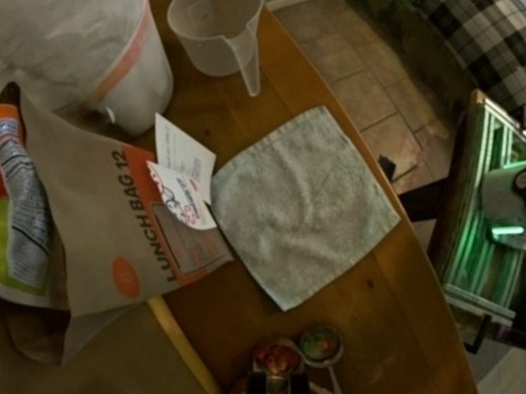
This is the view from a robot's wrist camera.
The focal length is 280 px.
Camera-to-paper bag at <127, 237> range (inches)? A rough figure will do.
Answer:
7
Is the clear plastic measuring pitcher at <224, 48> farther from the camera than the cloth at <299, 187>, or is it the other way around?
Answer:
cloth
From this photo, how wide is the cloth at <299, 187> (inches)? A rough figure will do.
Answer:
9
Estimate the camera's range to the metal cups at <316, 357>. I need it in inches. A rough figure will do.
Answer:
14
